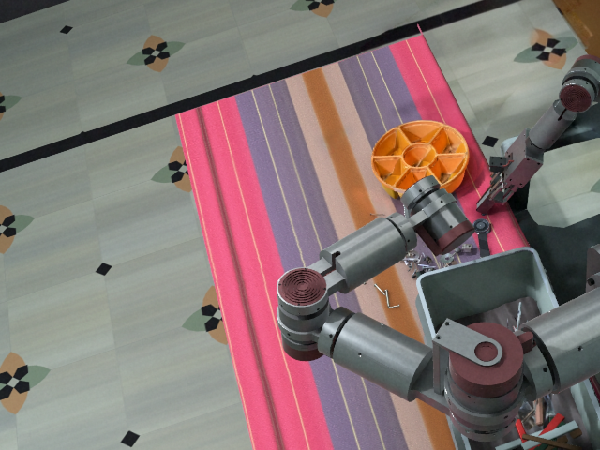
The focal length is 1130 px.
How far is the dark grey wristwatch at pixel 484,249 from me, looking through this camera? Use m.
approximately 2.28 m
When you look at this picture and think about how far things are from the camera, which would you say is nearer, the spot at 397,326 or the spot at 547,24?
the spot at 397,326
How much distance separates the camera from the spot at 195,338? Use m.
approximately 3.12 m
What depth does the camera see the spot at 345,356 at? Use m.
approximately 1.60 m
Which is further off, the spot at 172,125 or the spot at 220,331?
the spot at 172,125
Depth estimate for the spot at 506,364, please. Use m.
approximately 1.42 m
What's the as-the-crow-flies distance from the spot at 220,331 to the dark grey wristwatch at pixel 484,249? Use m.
approximately 1.06 m
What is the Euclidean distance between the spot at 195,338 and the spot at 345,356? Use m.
approximately 1.57 m
